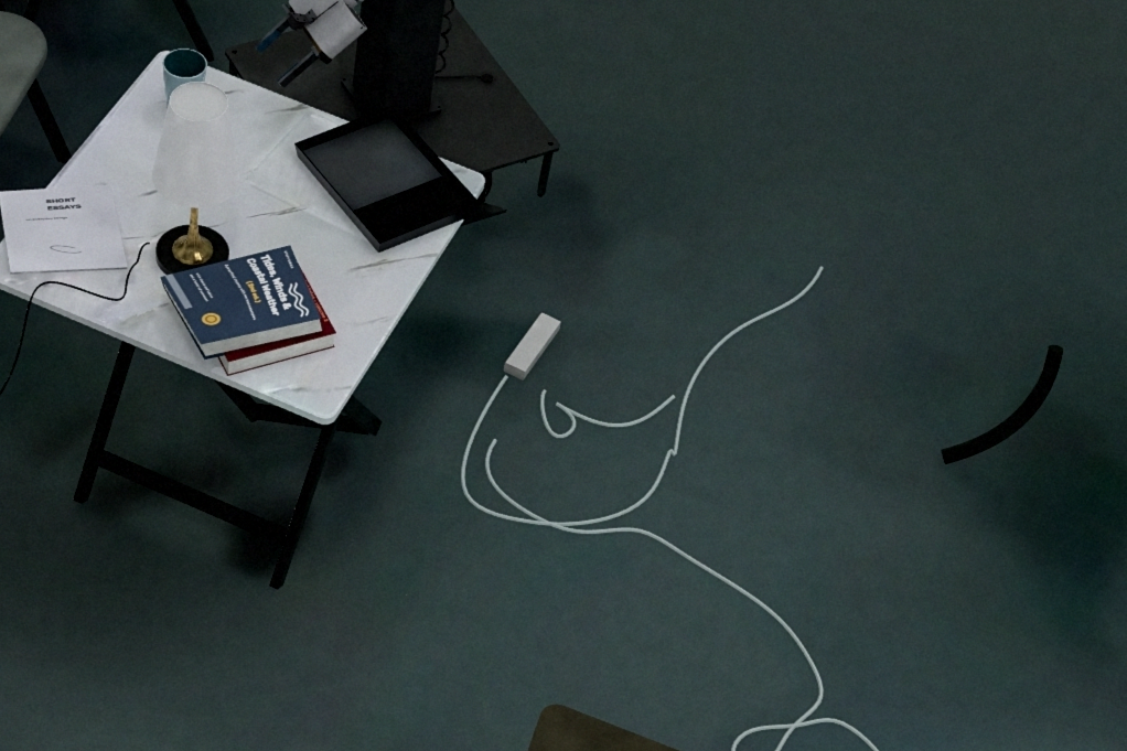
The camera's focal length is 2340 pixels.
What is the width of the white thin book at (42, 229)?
0.21 m, roughly.
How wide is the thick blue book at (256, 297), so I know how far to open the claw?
Approximately 0.24 m.
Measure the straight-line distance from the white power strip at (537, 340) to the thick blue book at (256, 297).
My estimate is 1.20 m.
